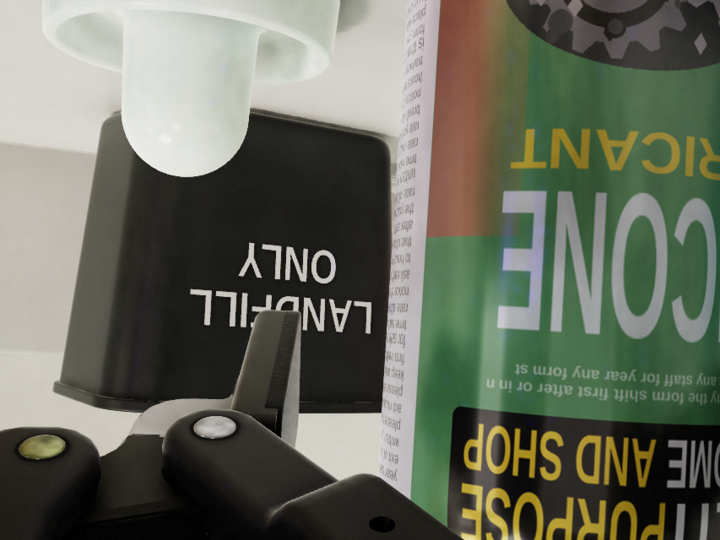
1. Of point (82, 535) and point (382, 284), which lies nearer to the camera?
Point (82, 535)
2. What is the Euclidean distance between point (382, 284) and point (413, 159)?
About 40.3 cm
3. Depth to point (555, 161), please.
About 14.2 cm
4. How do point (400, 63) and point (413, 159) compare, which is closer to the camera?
Point (413, 159)
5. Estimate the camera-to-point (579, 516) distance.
About 13.7 cm
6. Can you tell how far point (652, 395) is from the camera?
About 13.8 cm
